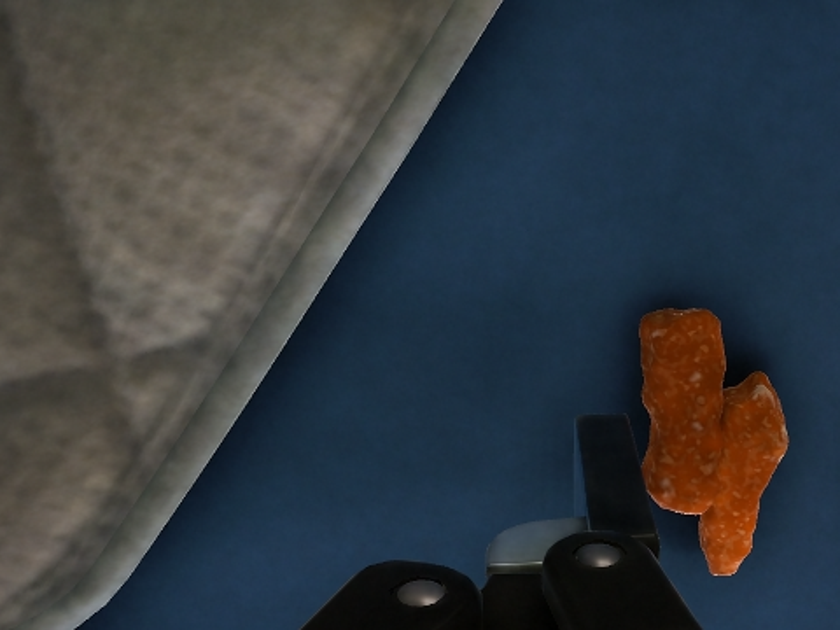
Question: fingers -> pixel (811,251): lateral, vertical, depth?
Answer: right by 1.2 cm / up by 2.7 cm / forward by 2.0 cm

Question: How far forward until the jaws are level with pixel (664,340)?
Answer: 1.1 cm

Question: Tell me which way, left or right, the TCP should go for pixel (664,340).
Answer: left

